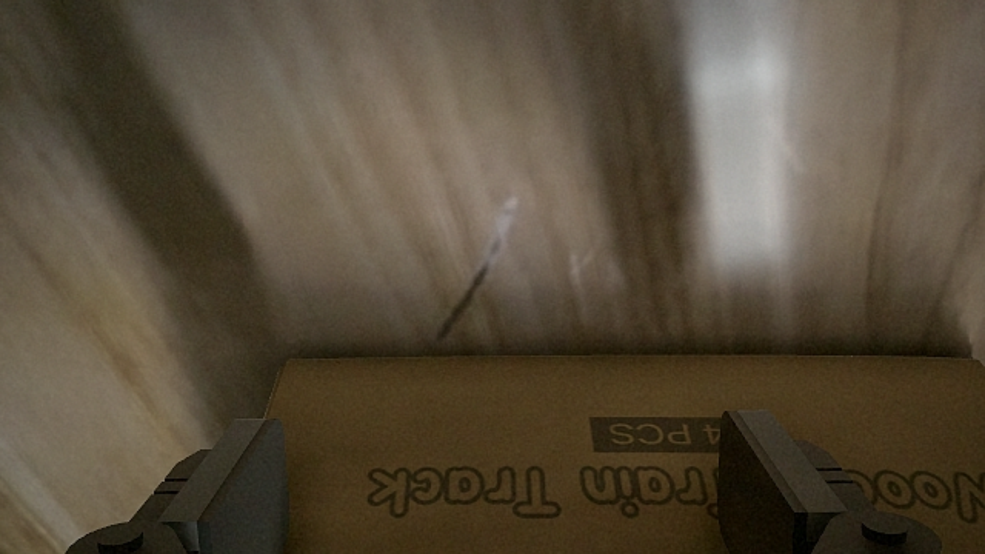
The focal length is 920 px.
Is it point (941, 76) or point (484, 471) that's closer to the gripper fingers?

point (484, 471)

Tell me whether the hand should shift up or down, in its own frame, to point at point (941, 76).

up

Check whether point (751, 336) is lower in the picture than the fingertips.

no

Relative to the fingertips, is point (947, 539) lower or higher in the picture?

lower

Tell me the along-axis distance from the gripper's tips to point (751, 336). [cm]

3.9

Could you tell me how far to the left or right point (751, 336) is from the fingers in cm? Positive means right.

+5.1

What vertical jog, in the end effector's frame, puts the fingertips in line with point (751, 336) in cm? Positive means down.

-1.1

